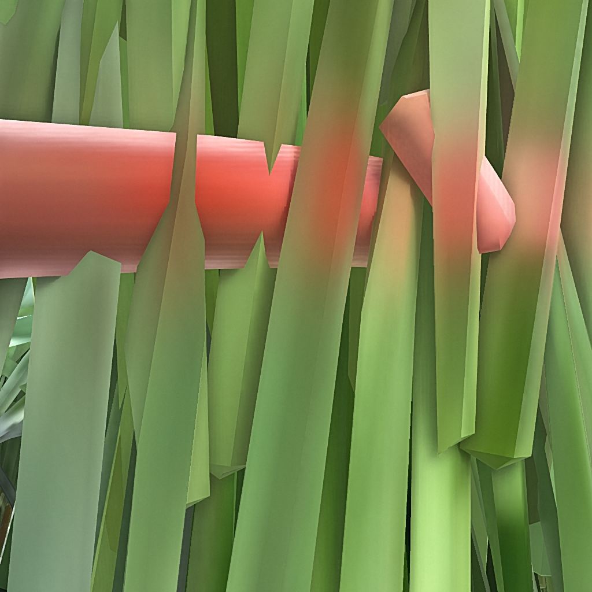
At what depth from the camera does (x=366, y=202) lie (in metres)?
0.04

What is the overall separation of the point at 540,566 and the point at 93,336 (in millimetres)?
54

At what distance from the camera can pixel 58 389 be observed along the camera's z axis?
0.03 meters

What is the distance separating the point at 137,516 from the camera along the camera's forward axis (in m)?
0.03

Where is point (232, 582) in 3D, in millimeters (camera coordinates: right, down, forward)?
(-4, 16, 32)

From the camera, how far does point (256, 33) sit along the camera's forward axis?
0.122 feet

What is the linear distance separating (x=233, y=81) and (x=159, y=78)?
26 millimetres

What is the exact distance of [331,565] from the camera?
0.157 ft

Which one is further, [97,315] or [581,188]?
[581,188]

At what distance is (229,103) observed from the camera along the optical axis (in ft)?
0.19

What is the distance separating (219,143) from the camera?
35mm

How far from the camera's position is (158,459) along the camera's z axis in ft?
0.10

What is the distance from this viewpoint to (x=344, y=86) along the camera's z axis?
0.04m

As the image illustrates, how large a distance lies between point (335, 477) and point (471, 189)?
0.085 feet

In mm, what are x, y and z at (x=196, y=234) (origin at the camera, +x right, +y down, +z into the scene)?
(-6, -4, 33)

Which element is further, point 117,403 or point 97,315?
point 117,403

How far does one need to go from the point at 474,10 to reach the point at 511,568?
0.132 feet

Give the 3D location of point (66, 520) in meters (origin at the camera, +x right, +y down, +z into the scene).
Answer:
(-0.011, 0.011, 0.029)
